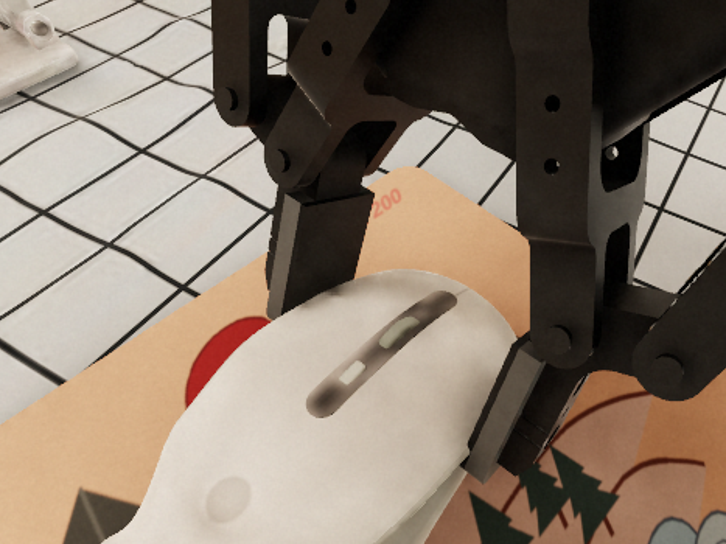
### Estimate how far from the lens point (x=582, y=345) is. Give it in millimetres.
Point (x=582, y=345) appears at a camera distance of 83 mm.

### quick check: the white phone stand at (x=3, y=58) or the white mouse at (x=310, y=420) closer to cam?
Looking at the white phone stand at (x=3, y=58) and the white mouse at (x=310, y=420), what sits nearer the lens is the white mouse.

### Distance of point (x=459, y=369) from the lens? Give it in millimetres.
Looking through the camera, point (x=459, y=369) is about 118 mm away.

### the depth at point (x=145, y=83)? Give it in millimetres.
The camera depth at point (x=145, y=83) is 324 mm.

### What distance is point (x=389, y=317) from the camera at? Give it in millimetres.
In this image, the depth of point (x=389, y=317) is roughly 128 mm.

